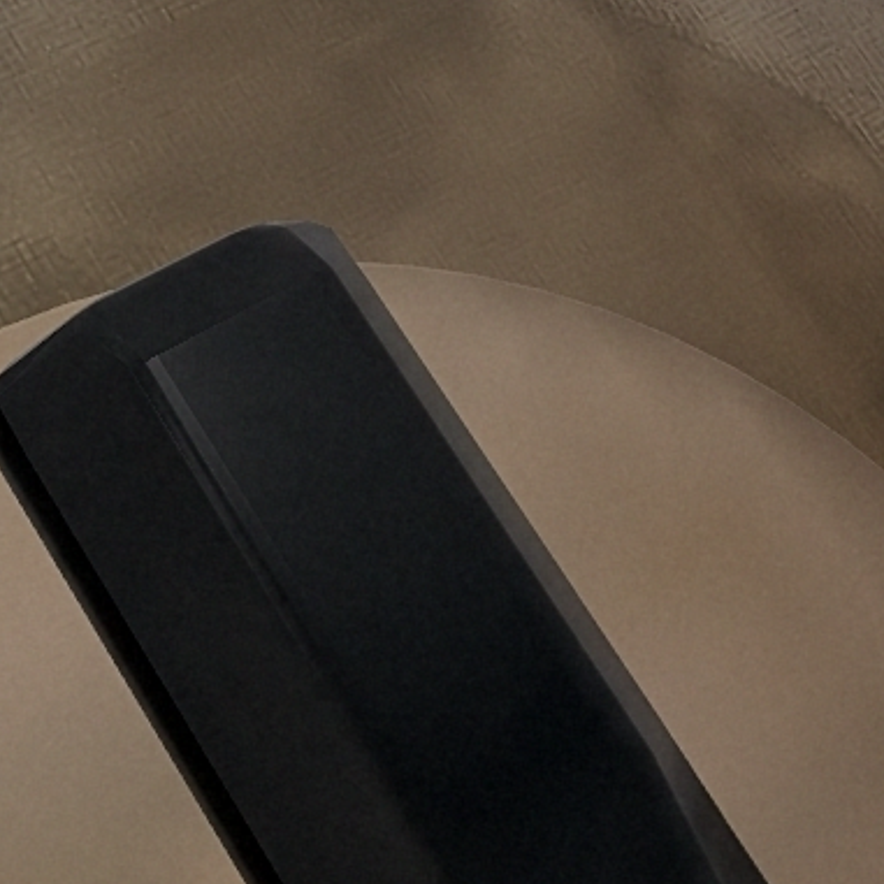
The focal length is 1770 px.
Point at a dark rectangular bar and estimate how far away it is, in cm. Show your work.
Position in the image: (472, 680)
Edges: (202, 811), (563, 574)
Size in the image = √((563 − 202)² + (811 − 574)²) = 432 px
True size ≈ 4.3 cm
Distance from the camera = focal length × true size ÷ size in the image = 1770 × 4.3 ÷ 432 = 17.6 cm
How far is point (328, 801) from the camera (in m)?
0.16
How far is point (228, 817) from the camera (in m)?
0.17
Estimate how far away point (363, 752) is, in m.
0.16
